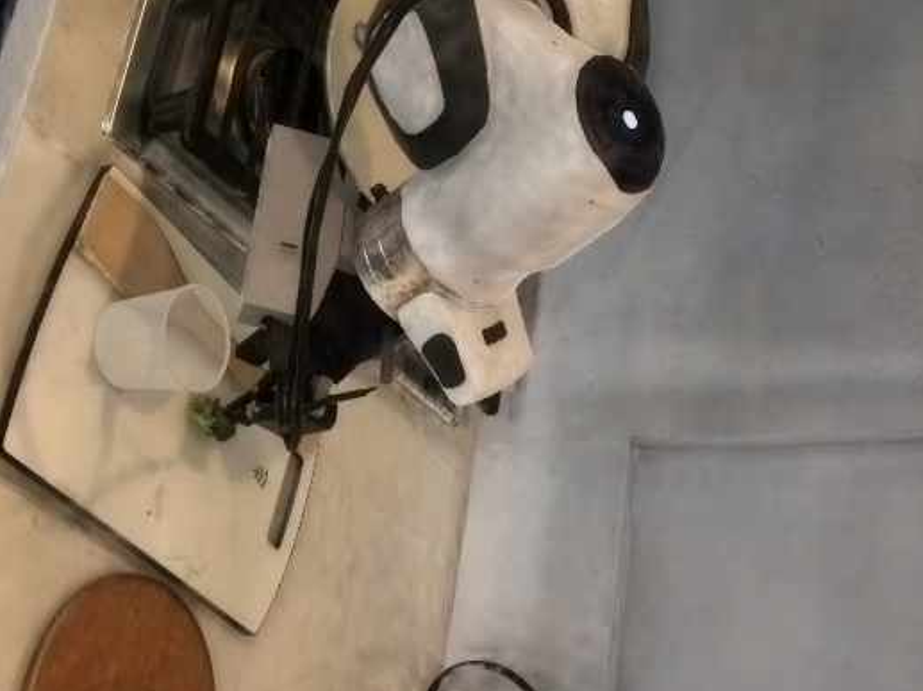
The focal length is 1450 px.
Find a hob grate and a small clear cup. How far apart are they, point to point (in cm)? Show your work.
Hob grate: pixel (166, 116), depth ~ 98.9 cm
Small clear cup: pixel (175, 324), depth ~ 95.9 cm
Offset across the image ~ 14.2 cm
Depth offset = 98.9 - 95.9 = 3.0 cm
Total distance = sqrt(offset across the image**2 + depth offset**2) = sqrt(14.2**2 + 3.0**2) = 14.5 cm
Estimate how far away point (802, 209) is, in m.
1.280
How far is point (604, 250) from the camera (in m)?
1.380
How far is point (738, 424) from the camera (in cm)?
122.5
